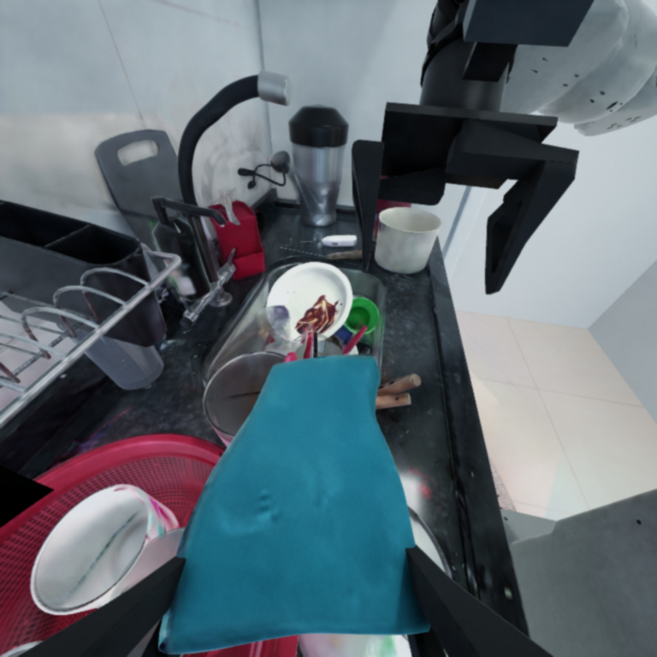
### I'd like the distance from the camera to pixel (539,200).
about 16.1 cm

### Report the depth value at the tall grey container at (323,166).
about 76.2 cm

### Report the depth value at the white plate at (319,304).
about 69.9 cm

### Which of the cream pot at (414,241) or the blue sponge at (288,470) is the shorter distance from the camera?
the blue sponge

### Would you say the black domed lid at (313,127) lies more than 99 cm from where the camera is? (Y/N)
N

